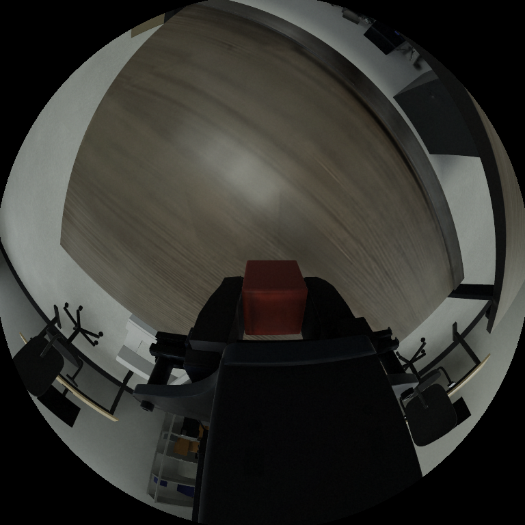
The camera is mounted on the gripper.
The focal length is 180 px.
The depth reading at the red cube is 82 mm.
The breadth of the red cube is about 29 mm.
